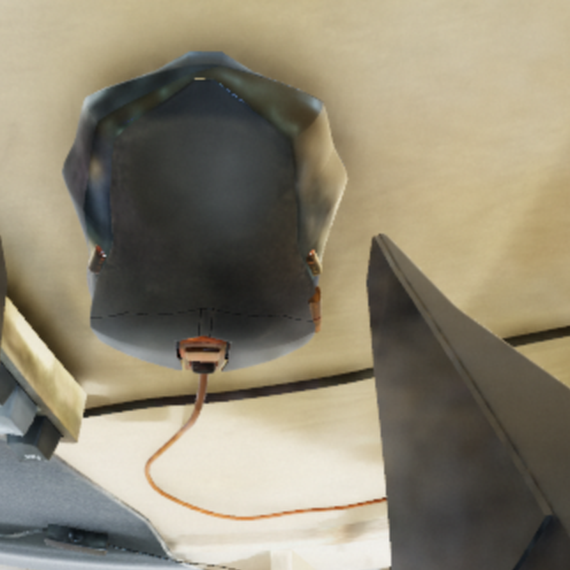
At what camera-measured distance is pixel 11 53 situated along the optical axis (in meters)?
0.12

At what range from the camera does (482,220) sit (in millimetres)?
175

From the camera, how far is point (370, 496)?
433mm

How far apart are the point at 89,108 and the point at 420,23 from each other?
0.07 meters

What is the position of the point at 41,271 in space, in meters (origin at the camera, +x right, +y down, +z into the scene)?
(-0.079, -0.002, 0.184)

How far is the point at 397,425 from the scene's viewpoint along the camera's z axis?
0.11m

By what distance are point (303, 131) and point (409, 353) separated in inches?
2.05

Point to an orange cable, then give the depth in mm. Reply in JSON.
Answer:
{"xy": [204, 385], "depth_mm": 228}

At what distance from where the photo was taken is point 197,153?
0.11 m

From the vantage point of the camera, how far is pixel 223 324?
0.14 m

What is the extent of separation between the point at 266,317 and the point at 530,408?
0.262ft

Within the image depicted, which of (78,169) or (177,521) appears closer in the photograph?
(78,169)

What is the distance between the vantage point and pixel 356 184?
0.16 m

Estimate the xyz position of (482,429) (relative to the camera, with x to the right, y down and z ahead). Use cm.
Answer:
(2.6, 2.0, 7.5)

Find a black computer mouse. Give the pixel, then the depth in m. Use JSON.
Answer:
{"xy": [211, 269], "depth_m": 0.126}

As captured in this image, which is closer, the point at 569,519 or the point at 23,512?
the point at 569,519

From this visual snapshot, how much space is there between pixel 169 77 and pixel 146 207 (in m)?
0.03

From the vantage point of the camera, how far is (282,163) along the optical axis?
120 millimetres

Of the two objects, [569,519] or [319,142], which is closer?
[569,519]
